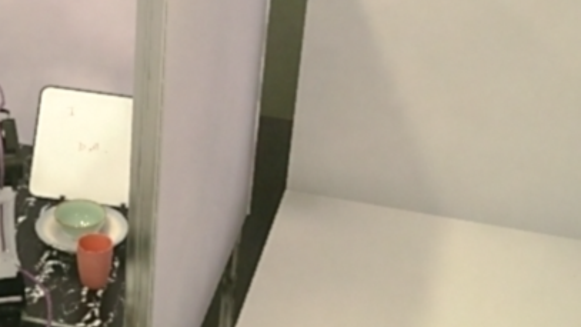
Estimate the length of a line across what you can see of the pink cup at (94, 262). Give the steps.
True size ≈ 12.4 cm
Endpoints: (94, 232), (94, 289)
Size in pixels = 289 - 232 = 57 px
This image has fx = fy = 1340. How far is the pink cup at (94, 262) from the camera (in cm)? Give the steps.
Distance = focal length · true size / size in pixels = 1340 · 12.4 / 57 = 291.5 cm
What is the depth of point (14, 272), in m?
2.685
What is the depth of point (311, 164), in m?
3.292
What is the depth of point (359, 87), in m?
3.152
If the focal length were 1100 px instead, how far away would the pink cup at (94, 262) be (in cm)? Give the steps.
Distance = focal length · true size / size in pixels = 1100 · 12.4 / 57 = 239.3 cm
